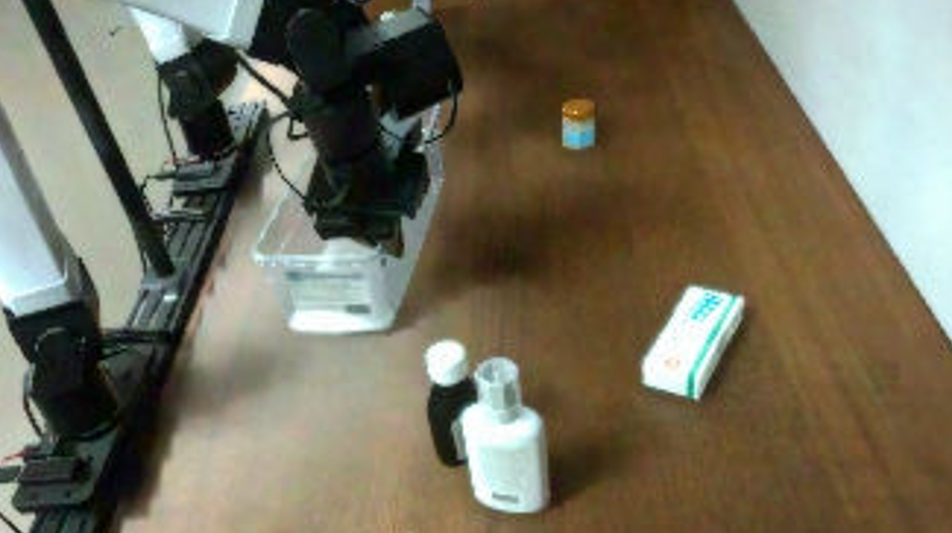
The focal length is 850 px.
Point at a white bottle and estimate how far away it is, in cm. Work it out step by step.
Position in the image: (496, 475)
Edge pixels: (469, 460), (547, 455)
Size in pixels = sqrt((547 - 469)^2 + (460 - 455)^2) = 78 px
Actual size ≈ 6.2 cm
Depth = focal length * actual size / size in pixels = 850 * 6.2 / 78 = 67.6 cm
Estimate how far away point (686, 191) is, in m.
0.98
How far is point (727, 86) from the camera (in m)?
1.16
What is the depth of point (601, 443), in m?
0.72
